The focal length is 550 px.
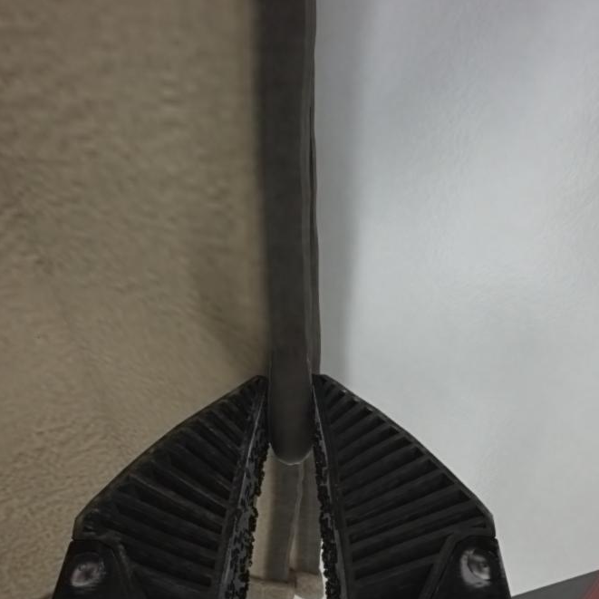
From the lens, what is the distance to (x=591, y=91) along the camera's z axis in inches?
6.49

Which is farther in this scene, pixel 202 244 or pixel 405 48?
pixel 405 48

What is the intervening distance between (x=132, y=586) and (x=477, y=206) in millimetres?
148

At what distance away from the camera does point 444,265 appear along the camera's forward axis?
19.4 centimetres

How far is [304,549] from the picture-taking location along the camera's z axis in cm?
22.4

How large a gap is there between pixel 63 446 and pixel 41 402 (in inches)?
0.91

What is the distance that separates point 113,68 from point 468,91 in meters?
0.097

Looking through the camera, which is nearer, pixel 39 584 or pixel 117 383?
pixel 117 383

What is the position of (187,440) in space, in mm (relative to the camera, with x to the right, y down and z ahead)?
(-23, 29, 114)

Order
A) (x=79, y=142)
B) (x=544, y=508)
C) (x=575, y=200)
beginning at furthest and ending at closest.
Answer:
(x=544, y=508)
(x=575, y=200)
(x=79, y=142)

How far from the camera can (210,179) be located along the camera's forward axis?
0.118 meters

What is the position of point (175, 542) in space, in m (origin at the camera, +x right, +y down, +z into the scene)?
(-0.021, 0.040, 0.091)

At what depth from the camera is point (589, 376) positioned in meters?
0.260

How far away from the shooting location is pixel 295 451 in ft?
0.399

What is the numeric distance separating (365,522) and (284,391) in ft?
0.110

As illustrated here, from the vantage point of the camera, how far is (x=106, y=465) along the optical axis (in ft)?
0.669

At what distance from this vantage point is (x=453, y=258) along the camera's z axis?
193mm

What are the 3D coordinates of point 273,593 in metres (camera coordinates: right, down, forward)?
(-0.011, 0.125, 0.231)

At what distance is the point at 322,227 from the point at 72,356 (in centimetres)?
8.6

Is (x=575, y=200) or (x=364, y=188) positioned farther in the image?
(x=575, y=200)

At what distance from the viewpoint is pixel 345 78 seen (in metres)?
0.146

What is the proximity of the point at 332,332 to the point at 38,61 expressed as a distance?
12.4cm

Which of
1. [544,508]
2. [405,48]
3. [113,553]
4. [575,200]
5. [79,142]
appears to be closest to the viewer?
[113,553]
